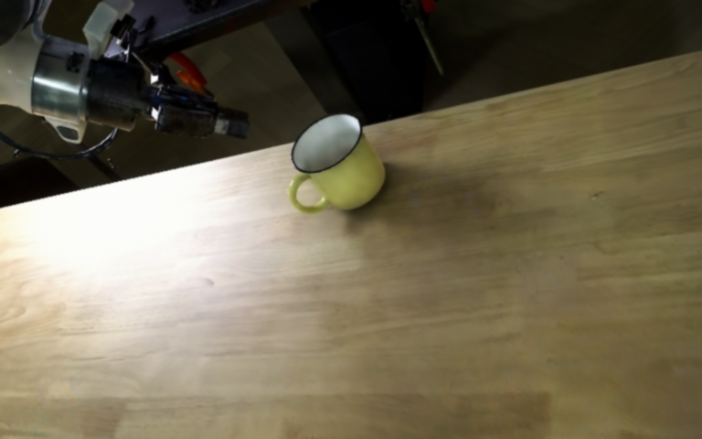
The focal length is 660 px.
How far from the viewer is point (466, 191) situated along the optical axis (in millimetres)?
757

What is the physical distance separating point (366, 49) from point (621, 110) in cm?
116.1

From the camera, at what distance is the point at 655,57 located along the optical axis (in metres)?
1.68

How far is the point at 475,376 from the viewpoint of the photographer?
2.018 feet

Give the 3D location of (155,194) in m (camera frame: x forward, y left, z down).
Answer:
(1.056, 0.313, -0.040)

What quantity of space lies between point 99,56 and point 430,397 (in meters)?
0.49

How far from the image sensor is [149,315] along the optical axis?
88.2 centimetres

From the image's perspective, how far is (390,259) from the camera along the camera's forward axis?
2.455 ft

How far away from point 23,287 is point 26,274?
2.8 centimetres

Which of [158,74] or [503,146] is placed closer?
[503,146]

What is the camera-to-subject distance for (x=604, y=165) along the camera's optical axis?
0.69 meters

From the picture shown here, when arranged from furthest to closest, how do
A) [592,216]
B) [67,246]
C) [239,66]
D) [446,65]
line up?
[239,66] > [446,65] > [67,246] > [592,216]

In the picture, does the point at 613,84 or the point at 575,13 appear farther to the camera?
the point at 575,13

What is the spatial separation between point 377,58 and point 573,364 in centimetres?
137.5

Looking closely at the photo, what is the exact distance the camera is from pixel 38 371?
920 millimetres

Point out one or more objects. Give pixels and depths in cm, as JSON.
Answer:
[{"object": "yellow enamel cup", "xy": [353, 156], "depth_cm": 76.8}]

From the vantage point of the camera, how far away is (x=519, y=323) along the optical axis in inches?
24.69

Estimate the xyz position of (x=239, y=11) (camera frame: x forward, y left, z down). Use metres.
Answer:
(1.081, 0.182, -0.341)
